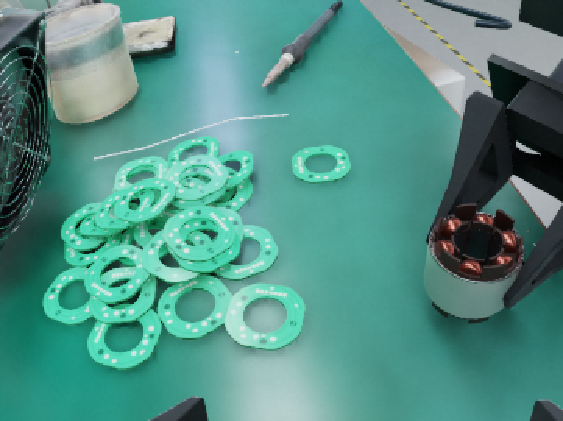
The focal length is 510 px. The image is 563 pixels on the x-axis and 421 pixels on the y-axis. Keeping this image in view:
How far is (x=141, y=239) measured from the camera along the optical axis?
1.015 ft

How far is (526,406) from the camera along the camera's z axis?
8.19 inches

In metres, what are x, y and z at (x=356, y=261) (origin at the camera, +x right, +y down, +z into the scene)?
(0.043, 0.029, 0.288)

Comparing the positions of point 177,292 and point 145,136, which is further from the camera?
point 145,136

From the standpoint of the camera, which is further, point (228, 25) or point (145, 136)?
point (228, 25)

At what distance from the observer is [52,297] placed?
28.4cm

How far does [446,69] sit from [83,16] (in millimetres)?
917

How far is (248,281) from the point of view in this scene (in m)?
0.28

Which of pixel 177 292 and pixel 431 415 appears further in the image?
pixel 177 292

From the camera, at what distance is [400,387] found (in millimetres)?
226

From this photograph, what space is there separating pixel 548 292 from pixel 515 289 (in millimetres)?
65

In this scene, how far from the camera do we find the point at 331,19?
557 millimetres

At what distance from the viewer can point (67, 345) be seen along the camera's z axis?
0.858 ft

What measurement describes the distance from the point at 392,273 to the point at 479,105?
10.5cm

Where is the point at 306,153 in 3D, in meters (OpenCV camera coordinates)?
(0.018, -0.041, 0.364)

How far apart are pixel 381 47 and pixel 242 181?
249 mm

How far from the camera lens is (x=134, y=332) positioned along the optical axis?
26.5cm

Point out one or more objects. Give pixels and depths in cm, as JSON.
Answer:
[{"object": "ring board", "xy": [178, 222], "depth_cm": 30.2}, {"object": "copper wound silver stator", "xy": [473, 254], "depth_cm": 23.8}, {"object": "cleaning sponge", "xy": [145, 31], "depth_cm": 53.3}, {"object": "black cable", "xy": [502, 22], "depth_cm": 31.5}]
